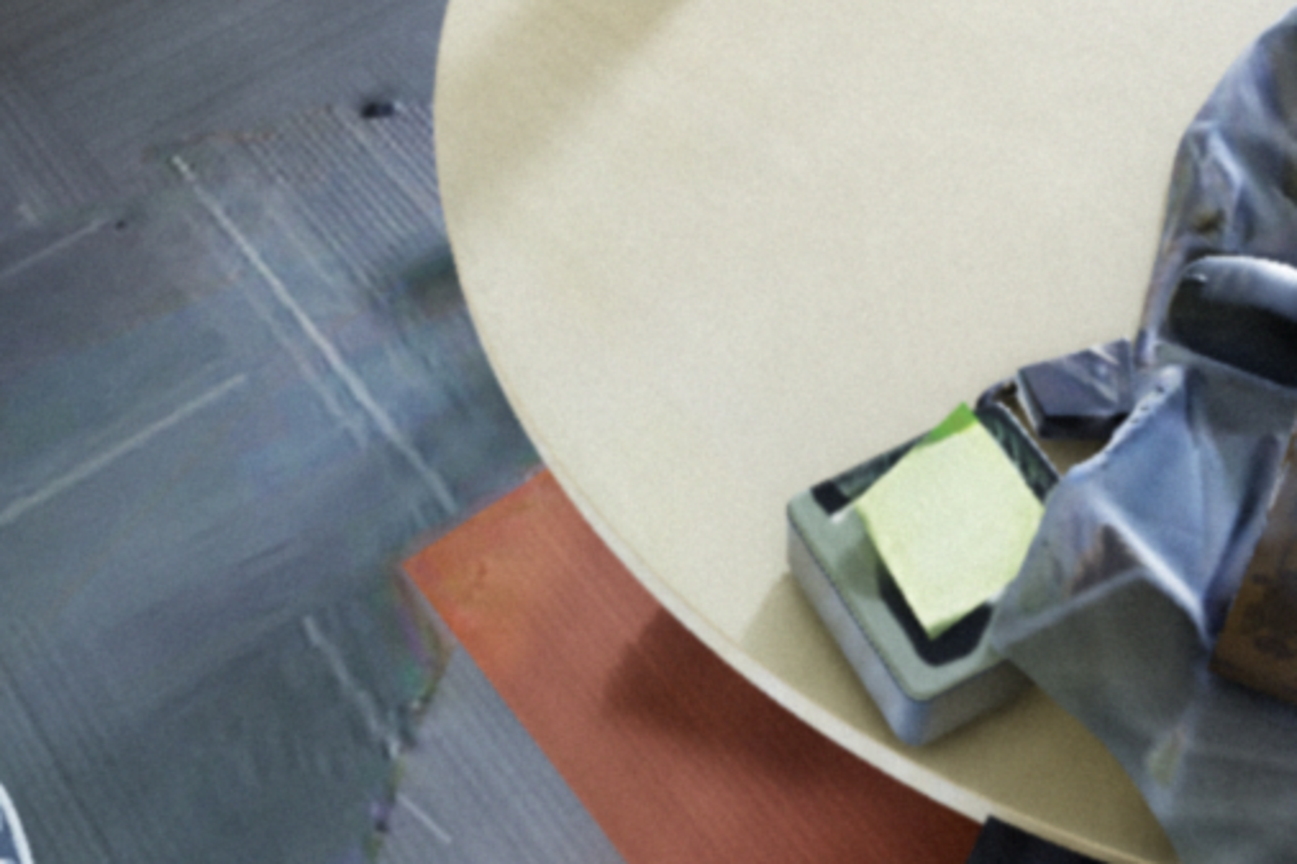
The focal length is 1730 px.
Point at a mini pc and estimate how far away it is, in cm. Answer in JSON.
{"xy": [924, 647], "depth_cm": 72.0}
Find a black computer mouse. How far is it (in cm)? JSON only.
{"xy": [1247, 326], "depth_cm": 84.7}
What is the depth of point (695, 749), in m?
1.507
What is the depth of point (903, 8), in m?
1.037
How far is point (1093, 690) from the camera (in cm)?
73.2
